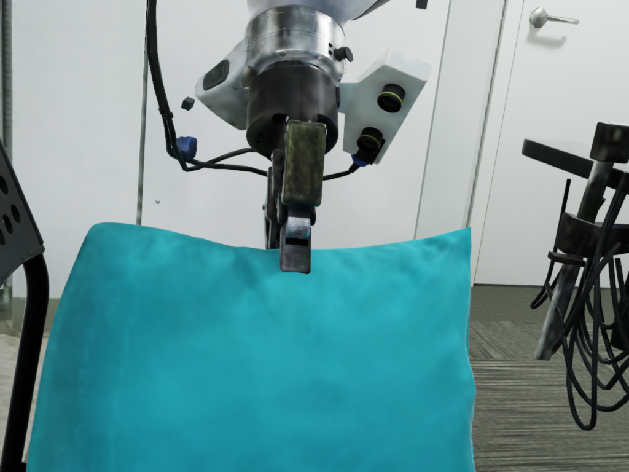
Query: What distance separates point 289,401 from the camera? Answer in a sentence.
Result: Point 289,401 has a depth from the camera of 44.1 centimetres.
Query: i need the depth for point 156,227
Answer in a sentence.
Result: In this image, the depth of point 156,227 is roughly 183.1 centimetres.
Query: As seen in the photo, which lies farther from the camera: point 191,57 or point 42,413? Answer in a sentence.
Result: Of point 191,57 and point 42,413, the one sitting further away is point 191,57.
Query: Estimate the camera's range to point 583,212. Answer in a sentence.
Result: The z-distance from the camera to point 583,212 is 66.4 centimetres.
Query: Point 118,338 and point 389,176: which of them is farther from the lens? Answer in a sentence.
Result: Between point 118,338 and point 389,176, the greater distance from the camera belongs to point 389,176.
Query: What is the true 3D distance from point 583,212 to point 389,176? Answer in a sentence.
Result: distance from point 583,212 to point 389,176 is roughly 127.6 centimetres
